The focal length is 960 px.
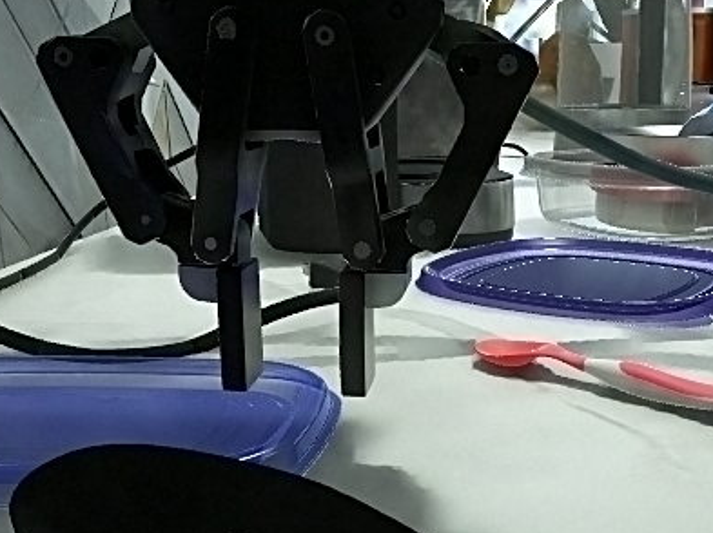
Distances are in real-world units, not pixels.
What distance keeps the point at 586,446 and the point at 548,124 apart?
0.163 metres

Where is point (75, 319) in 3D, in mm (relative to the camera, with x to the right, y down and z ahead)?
(-130, 26, 461)

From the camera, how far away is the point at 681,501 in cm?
24.6

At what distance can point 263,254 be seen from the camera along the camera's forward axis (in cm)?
62.2

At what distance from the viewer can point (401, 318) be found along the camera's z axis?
451 mm

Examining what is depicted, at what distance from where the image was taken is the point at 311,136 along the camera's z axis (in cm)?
26.7

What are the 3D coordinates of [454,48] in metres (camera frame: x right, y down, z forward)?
(0.026, -0.056, 0.254)

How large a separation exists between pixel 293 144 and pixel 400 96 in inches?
10.40

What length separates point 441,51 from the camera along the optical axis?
263mm

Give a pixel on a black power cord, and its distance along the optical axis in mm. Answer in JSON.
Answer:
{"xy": [39, 347], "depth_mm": 396}

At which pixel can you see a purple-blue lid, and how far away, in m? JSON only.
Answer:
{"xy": [688, 276], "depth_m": 0.518}

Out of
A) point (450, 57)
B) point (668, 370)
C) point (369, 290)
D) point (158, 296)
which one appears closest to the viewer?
point (450, 57)

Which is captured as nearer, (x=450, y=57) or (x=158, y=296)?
(x=450, y=57)

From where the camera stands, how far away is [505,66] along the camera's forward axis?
25.3 centimetres

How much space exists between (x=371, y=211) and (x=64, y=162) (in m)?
0.456

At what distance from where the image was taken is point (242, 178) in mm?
273

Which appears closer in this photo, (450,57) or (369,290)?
(450,57)

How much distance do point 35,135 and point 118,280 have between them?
0.459ft

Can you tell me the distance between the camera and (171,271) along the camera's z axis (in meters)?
0.575
